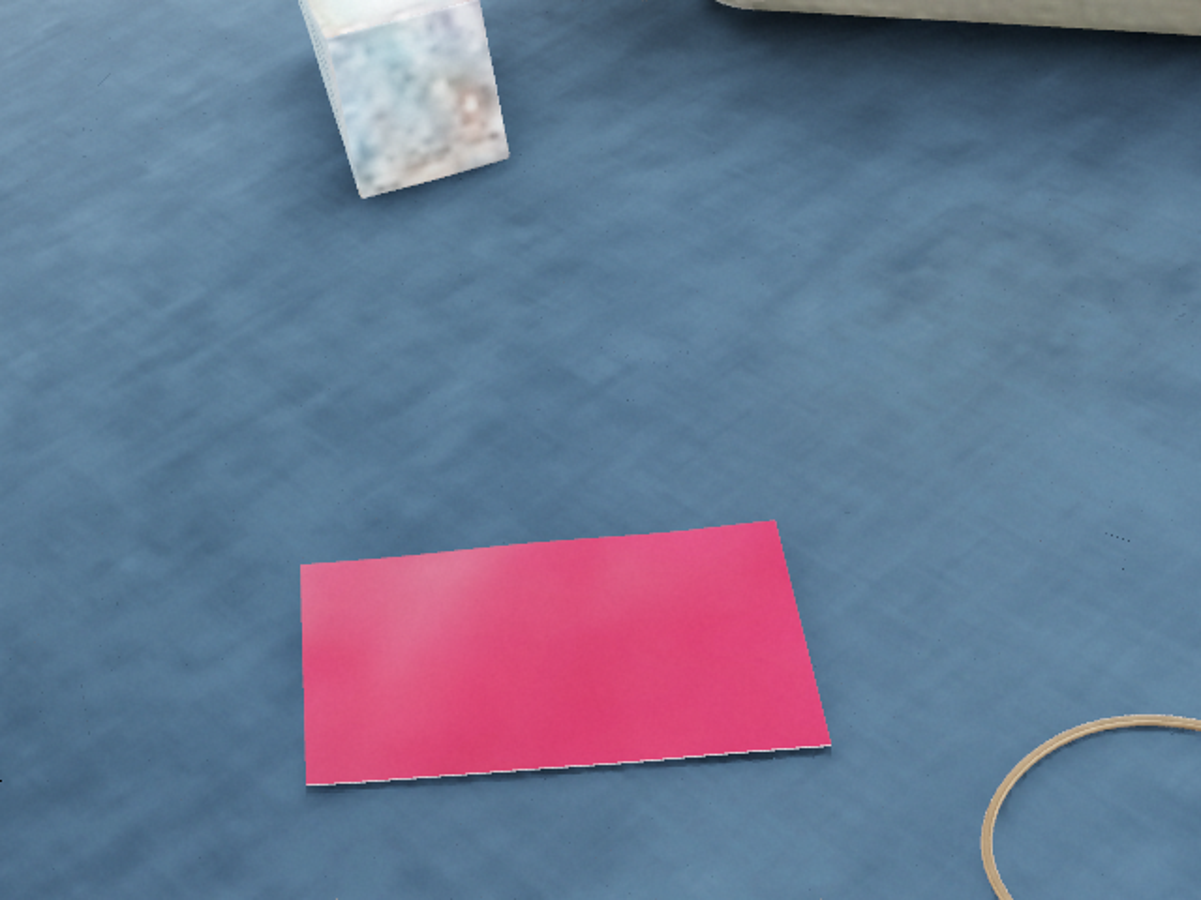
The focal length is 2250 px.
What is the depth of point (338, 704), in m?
0.319
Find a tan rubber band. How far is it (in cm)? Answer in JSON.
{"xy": [1046, 747], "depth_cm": 29.4}
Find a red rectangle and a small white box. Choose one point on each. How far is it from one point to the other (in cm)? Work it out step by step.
Red rectangle: at (575, 634), depth ≈ 32.2 cm
Small white box: at (421, 77), depth ≈ 40.8 cm
Offset in the image plane ≈ 9.9 cm
Depth offset = 40.8 - 32.2 = 8.6 cm
Straight-line distance = √(offset in the image plane² + depth offset²) = √(9.9² + 8.6²) = 13.1 cm
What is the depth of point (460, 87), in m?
0.412
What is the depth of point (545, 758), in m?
0.306
